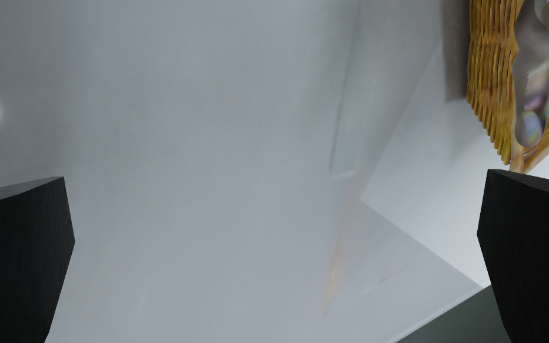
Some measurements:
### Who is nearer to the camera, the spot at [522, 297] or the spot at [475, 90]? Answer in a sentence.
Of the spot at [522, 297] and the spot at [475, 90], the one in front from the camera's view is the spot at [522, 297].

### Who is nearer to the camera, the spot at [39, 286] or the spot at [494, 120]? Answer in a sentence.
Of the spot at [39, 286] and the spot at [494, 120], the one in front from the camera's view is the spot at [39, 286].

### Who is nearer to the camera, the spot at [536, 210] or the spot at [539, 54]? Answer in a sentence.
Of the spot at [536, 210] and the spot at [539, 54], the one in front from the camera's view is the spot at [536, 210].

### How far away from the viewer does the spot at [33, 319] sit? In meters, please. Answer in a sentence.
Seen from the camera, the spot at [33, 319] lies at a depth of 0.070 metres.

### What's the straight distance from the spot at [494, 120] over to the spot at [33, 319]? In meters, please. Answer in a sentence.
Between the spot at [494, 120] and the spot at [33, 319], the distance is 0.409 metres.

